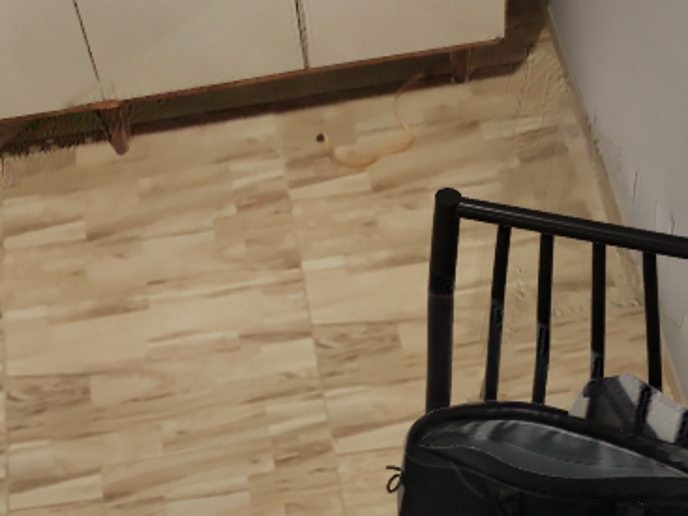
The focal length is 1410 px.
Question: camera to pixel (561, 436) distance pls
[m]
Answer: 1.70

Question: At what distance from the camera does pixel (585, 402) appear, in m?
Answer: 1.66

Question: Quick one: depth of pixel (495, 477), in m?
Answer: 1.63

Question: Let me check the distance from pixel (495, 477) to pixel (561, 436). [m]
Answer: 0.12

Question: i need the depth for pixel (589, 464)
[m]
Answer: 1.70

